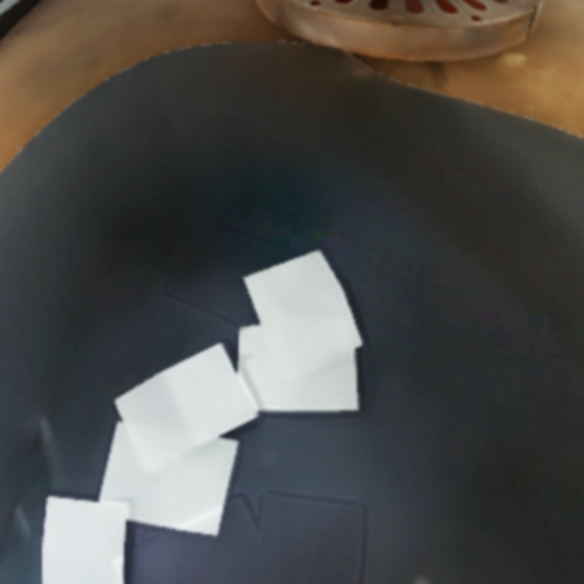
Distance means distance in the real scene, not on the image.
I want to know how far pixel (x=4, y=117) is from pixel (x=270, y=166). 126 millimeters.
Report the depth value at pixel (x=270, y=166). 150 millimeters.
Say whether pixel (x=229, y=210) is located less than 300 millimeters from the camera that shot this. Yes.
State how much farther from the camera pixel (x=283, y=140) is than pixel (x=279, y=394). 41 millimeters.
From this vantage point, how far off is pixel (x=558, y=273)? 125 millimeters.
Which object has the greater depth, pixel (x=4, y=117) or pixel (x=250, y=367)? Pixel (x=4, y=117).
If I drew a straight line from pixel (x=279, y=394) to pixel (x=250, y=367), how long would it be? 9 millimeters.
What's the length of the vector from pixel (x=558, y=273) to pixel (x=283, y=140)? 89 millimeters.
